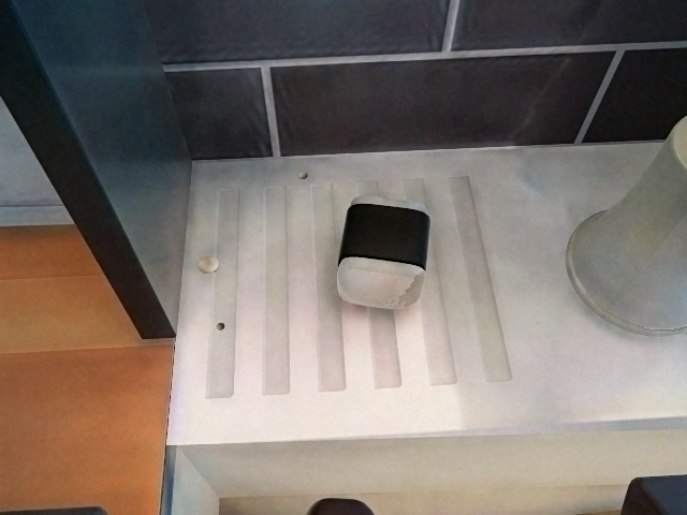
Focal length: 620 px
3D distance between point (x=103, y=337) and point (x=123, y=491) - 5.5 cm.
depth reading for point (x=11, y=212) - 24.0 cm.
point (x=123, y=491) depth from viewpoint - 19.4 cm.
